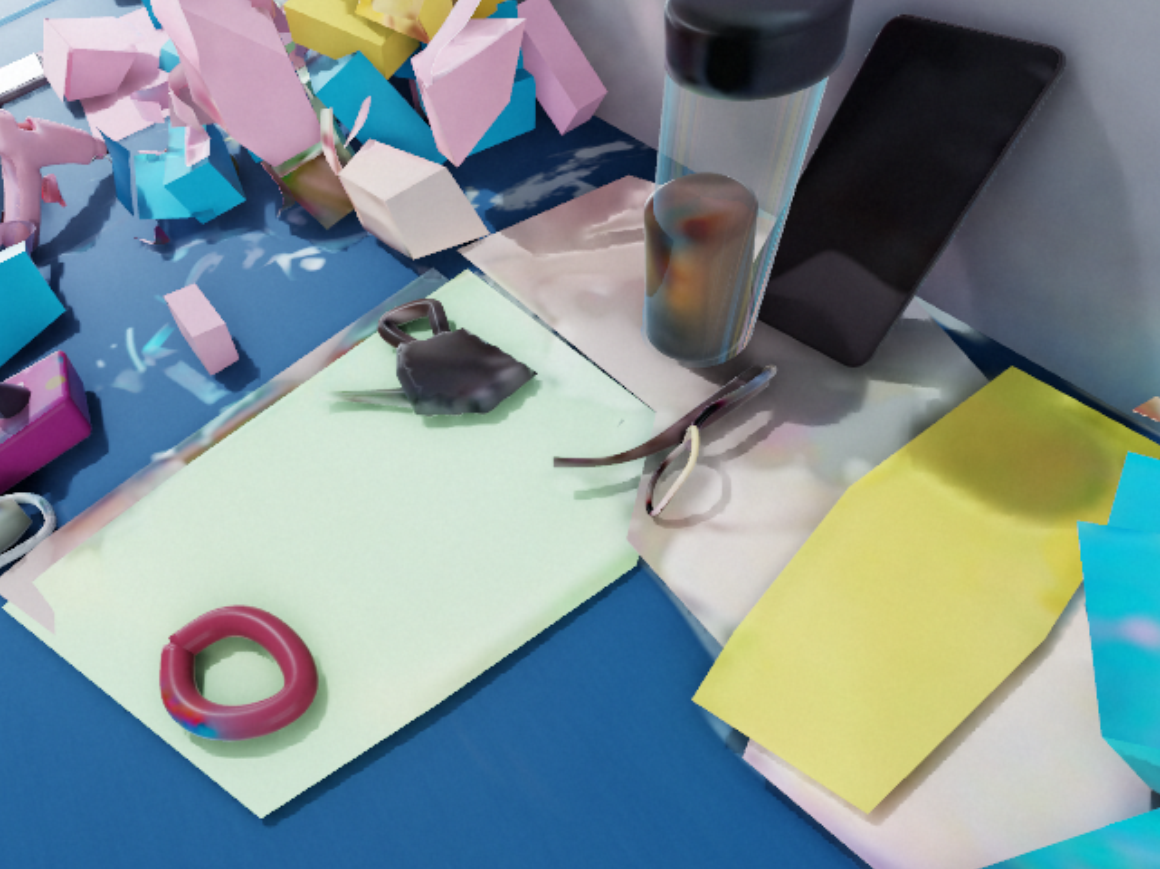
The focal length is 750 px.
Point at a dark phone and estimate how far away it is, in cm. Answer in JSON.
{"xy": [876, 219], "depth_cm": 36.6}
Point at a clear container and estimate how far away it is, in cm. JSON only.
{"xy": [699, 243], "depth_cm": 35.5}
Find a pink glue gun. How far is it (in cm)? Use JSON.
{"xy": [29, 138], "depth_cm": 60.5}
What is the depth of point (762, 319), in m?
0.430
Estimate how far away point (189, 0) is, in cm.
50.3
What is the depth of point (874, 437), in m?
0.377
